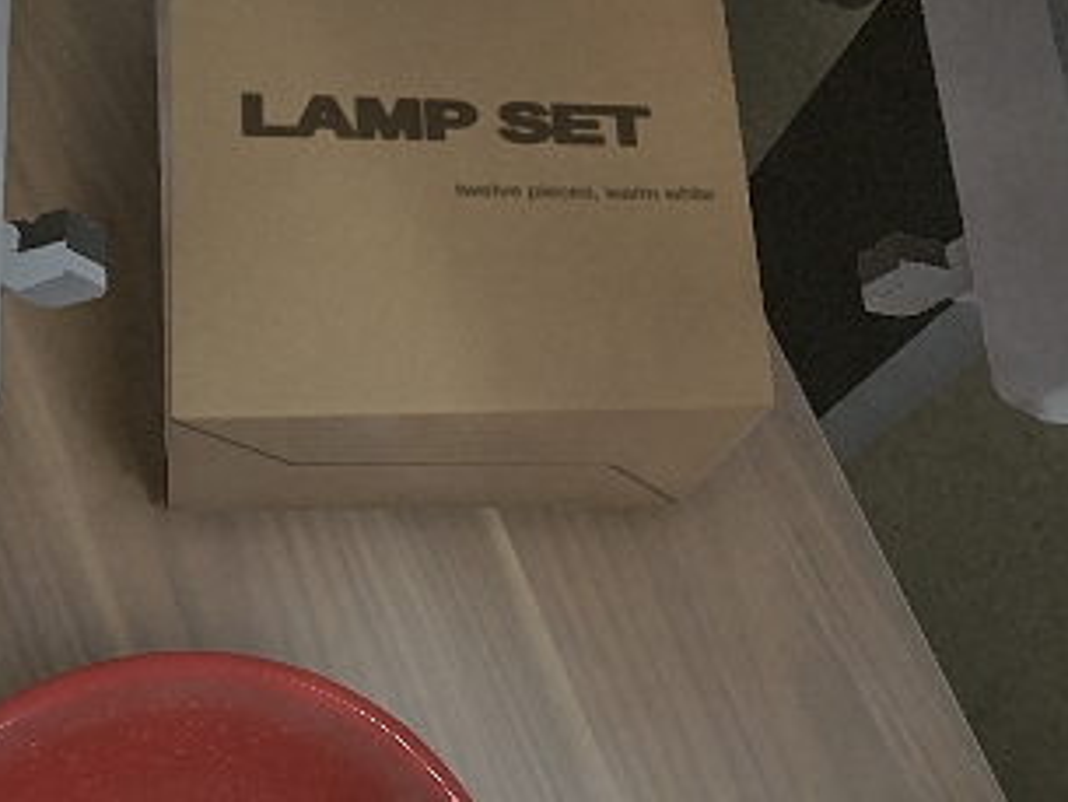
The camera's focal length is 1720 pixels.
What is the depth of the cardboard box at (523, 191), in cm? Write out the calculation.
True span: about 15.2 cm
Edges: (161, 198), (745, 188)
Span in pixels = sqrt((745 - 161)^2 + (198 - 188)^2) = 584 px
Distance = focal length * true span / span in pixels = 1720 * 15.2 / 584 = 44.8 cm
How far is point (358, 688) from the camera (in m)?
0.470
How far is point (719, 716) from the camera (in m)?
0.495
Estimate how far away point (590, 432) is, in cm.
44.5
